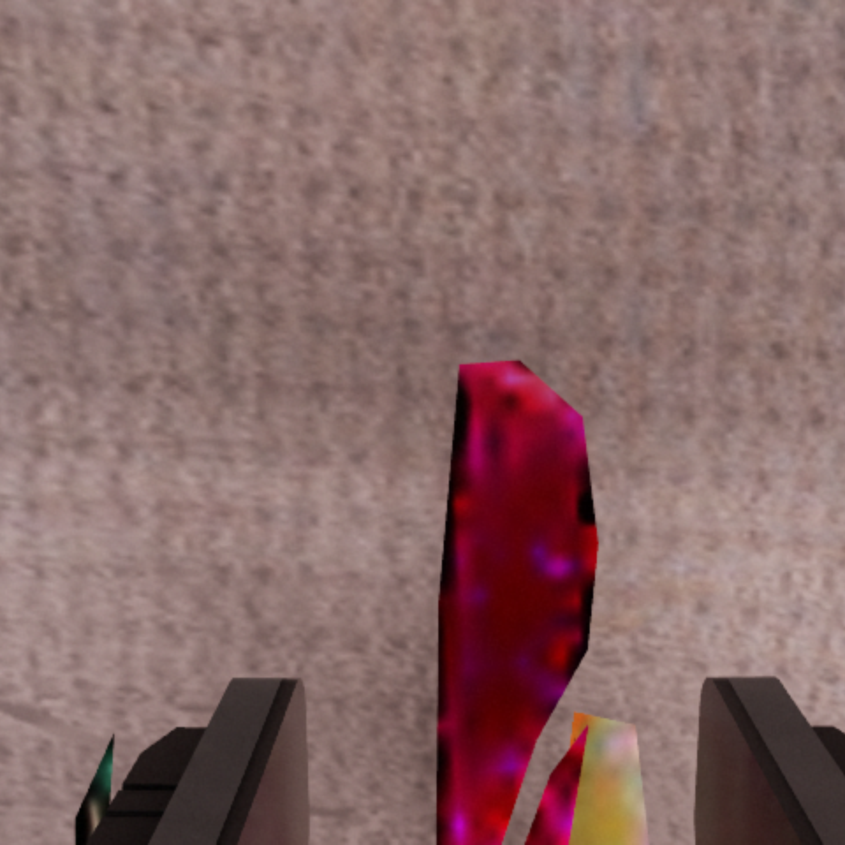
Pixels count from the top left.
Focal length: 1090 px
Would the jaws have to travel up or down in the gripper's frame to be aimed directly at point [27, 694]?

down

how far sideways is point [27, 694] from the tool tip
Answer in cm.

left: 8.2

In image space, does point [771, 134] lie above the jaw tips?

yes

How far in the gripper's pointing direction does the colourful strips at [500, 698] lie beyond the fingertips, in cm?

0.7

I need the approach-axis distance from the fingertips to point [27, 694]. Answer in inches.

3.2

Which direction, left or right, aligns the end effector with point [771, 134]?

right

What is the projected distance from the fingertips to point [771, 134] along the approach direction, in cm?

8.2

